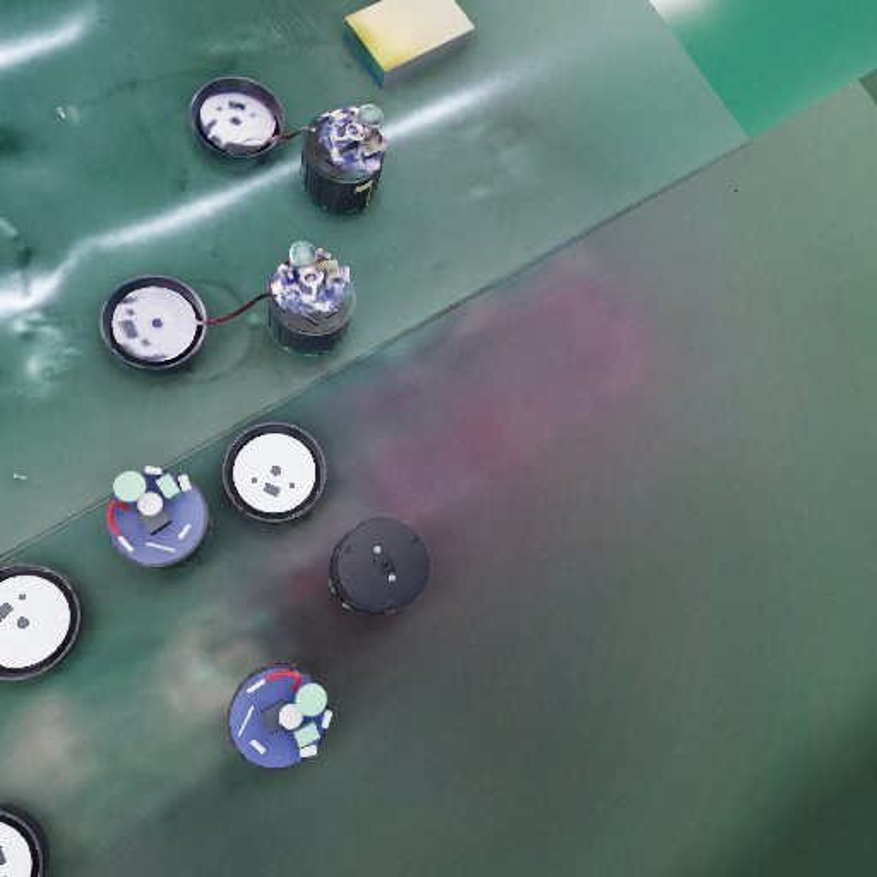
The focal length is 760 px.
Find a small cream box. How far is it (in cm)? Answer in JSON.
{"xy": [394, 43], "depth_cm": 59.2}
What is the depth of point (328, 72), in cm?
59.8
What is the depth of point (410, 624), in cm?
51.4
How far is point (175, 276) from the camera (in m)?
0.534
